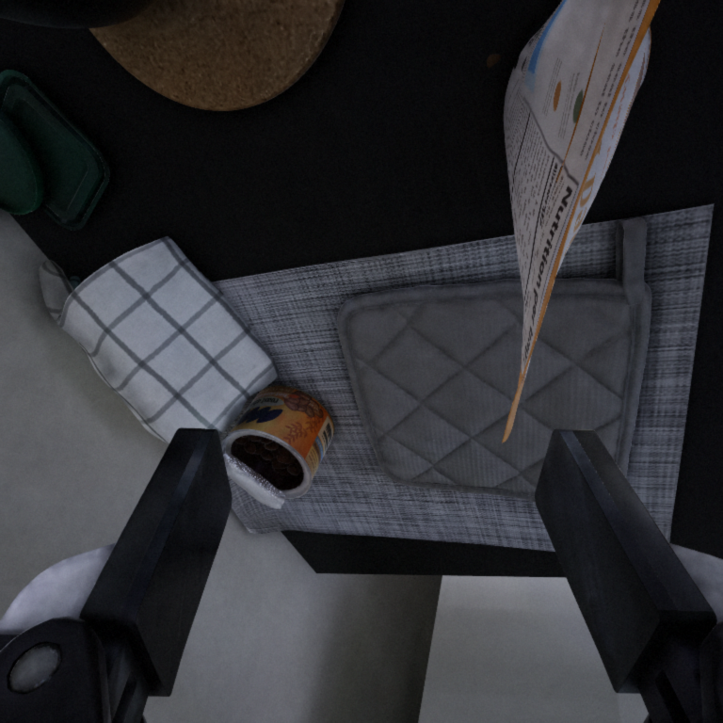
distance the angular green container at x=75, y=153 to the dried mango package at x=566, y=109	346 mm.
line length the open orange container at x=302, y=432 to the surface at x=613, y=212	274 mm.
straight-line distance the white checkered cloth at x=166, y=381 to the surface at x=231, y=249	117 mm.
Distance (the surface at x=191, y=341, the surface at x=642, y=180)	326 mm.
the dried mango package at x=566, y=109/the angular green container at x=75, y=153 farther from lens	The angular green container.
